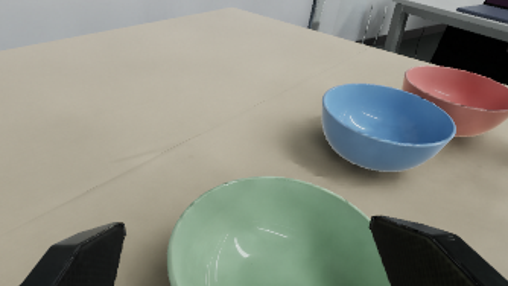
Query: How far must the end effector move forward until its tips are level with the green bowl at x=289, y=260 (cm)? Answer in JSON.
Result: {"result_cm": 9.6}
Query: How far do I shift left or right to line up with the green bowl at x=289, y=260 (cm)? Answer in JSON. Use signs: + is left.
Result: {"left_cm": -3.7}
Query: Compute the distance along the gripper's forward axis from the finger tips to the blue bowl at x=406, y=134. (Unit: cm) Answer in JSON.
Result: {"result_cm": 26.4}
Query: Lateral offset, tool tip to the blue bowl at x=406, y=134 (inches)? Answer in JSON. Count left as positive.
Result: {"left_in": -8.0}
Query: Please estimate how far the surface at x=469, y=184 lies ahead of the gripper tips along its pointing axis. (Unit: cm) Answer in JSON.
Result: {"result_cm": 20.5}
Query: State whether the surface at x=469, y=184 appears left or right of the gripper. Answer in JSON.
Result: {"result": "right"}
